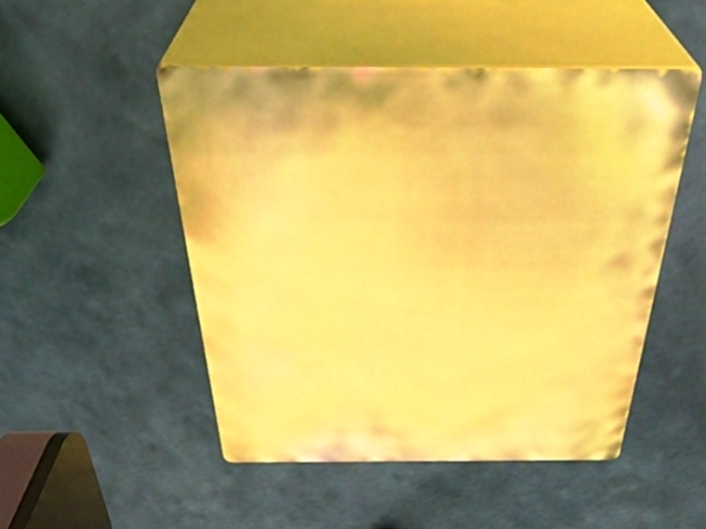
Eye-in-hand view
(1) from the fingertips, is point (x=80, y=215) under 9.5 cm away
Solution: no
